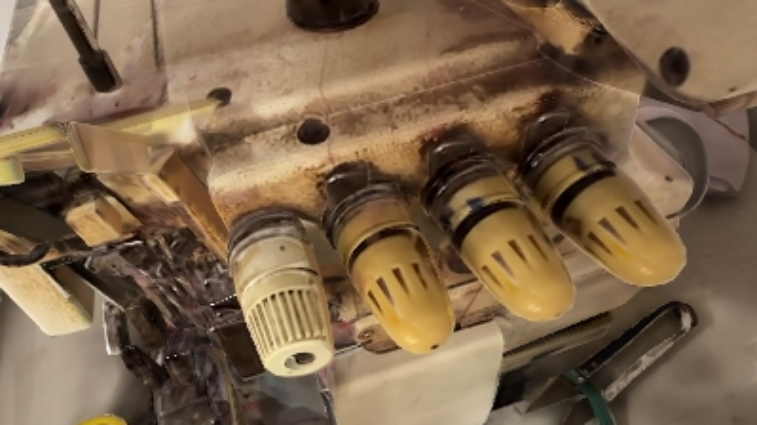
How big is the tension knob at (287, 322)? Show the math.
Real span ≈ 3.2 cm
Opposite edges: (267, 239), (301, 375)
Span in the image = √((301 − 267)² + (375 − 239)²) = 140 px
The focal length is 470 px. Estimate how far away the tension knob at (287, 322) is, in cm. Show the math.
Distance = focal length × real span / span in the image = 470 × 3.2 / 140 = 10.7 cm
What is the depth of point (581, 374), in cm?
24.9
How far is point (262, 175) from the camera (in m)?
0.108
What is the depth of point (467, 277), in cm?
17.0
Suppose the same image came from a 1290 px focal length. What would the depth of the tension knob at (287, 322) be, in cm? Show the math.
Distance = focal length × real span / span in the image = 1290 × 3.2 / 140 = 29.5 cm
